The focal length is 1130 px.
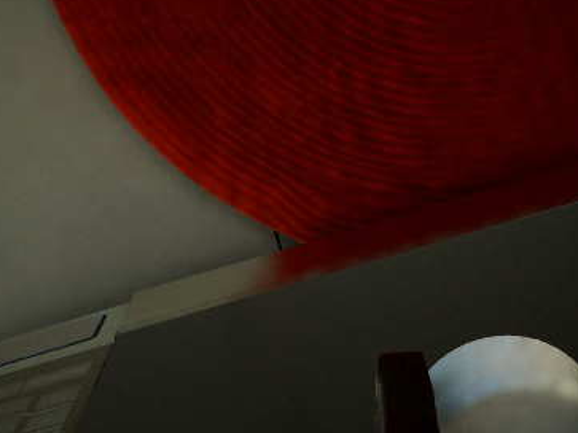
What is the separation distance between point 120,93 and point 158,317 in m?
0.104

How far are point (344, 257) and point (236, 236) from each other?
0.079m

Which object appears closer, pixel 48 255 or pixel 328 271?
pixel 328 271

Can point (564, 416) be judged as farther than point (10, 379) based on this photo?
No

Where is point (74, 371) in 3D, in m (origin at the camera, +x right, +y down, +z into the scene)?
(-0.084, 0.060, 0.437)

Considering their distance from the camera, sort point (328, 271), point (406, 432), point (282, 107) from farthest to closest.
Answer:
point (282, 107), point (328, 271), point (406, 432)

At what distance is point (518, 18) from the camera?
0.477 meters

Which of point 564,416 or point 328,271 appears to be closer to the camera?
point 564,416

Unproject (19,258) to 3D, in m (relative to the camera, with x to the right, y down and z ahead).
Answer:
(-0.124, 0.019, 0.521)

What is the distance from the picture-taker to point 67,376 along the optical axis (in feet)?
1.426

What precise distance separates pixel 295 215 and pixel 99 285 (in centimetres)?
9.8

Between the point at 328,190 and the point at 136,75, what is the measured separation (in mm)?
98

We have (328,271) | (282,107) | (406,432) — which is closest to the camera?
(406,432)

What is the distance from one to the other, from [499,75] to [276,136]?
0.100 m

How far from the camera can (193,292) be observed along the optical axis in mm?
468

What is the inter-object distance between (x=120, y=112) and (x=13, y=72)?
0.050 meters

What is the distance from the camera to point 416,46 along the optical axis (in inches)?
18.97

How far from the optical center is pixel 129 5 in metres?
0.481

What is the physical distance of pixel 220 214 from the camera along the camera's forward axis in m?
0.511

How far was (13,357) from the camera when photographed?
47.3 cm

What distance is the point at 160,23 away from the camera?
0.483 metres

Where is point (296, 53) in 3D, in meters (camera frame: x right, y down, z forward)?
(0.003, -0.070, 0.485)

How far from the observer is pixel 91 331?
0.472 m
